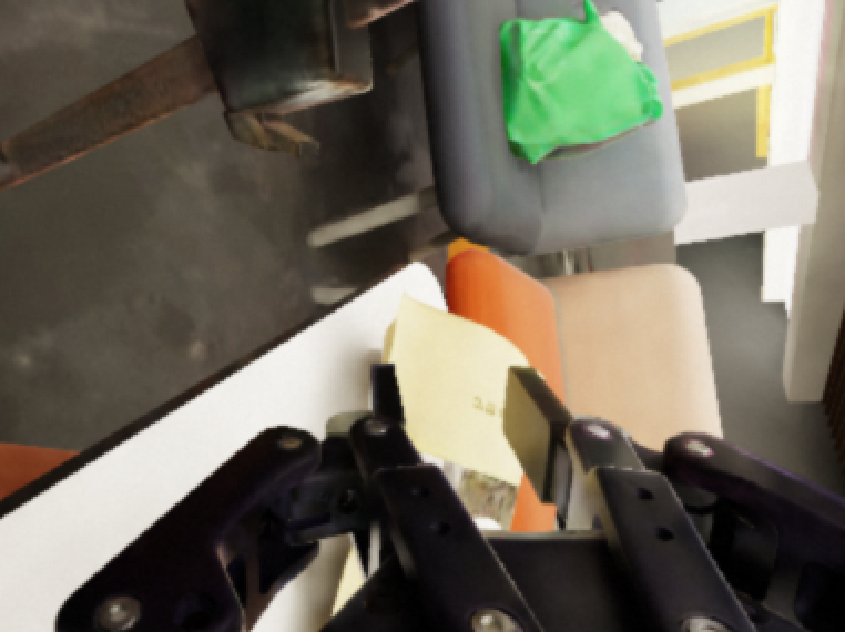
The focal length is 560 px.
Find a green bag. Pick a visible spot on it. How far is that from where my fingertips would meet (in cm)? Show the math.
Where the fingertips would meet: at (448, 393), depth ≈ 16.7 cm
Green bag: at (555, 89), depth ≈ 127.3 cm
Forward = object depth - fingertip depth = 127.3 - 16.7 = 110.6 cm
Right of the fingertips ≈ 44.8 cm
Down from the fingertips ≈ -50.7 cm
Total distance = √(forward² + right² + down²) = √(110.6² + 44.8² + (-50.7)²) = 129.7 cm
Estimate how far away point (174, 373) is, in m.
0.96
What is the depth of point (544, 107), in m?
1.26
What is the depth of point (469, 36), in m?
1.13
